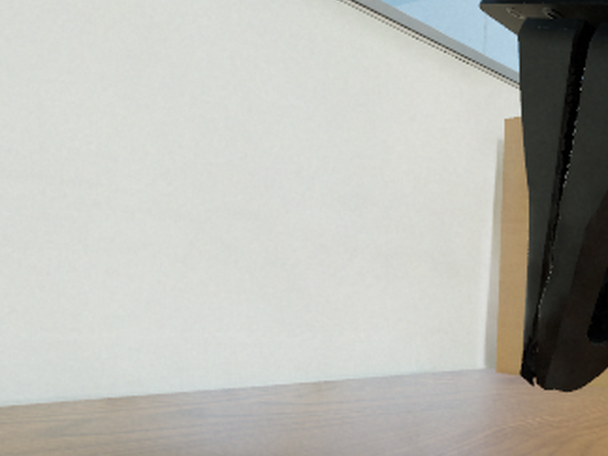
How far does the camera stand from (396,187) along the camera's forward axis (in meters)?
0.769

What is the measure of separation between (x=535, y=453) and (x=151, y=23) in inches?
16.67

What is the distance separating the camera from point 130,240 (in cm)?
57.6

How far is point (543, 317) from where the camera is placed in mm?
149

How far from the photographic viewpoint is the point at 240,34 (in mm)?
641

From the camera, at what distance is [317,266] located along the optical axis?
2.283ft

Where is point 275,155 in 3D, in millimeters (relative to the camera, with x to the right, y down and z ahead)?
(-21, -63, 665)

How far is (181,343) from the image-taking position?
1.975 ft

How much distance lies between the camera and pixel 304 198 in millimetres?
686

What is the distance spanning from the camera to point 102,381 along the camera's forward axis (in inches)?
22.06

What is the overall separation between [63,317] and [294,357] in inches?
8.44

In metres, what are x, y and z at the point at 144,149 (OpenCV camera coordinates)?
(-0.115, -0.056, 0.584)

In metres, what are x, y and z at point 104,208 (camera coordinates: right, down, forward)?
(-0.139, -0.012, 0.564)

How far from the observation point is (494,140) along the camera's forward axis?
88.9 cm

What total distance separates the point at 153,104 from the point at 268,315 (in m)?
0.201
